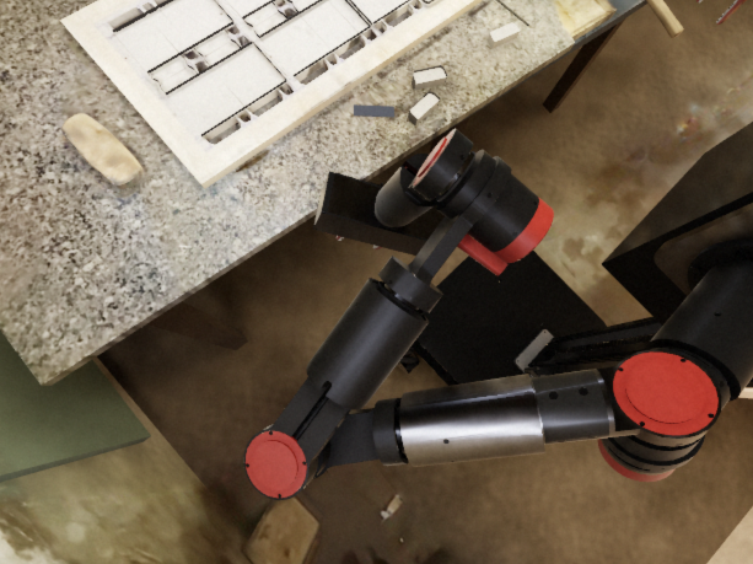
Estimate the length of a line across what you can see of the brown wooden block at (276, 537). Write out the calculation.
Real size: about 20.1 cm
Endpoints: (255, 528), (308, 551)
Size in the image = sqrt((308 - 255)^2 + (551 - 528)^2) = 58 px
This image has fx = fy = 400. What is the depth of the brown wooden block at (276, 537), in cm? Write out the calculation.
Depth = focal length * real size / size in the image = 400 * 20.1 / 58 = 138.6 cm
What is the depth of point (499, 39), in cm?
83.8
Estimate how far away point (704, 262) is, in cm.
41.9
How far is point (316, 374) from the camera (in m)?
0.312
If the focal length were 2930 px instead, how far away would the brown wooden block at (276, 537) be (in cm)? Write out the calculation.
Depth = focal length * real size / size in the image = 2930 * 20.1 / 58 = 1015.4 cm
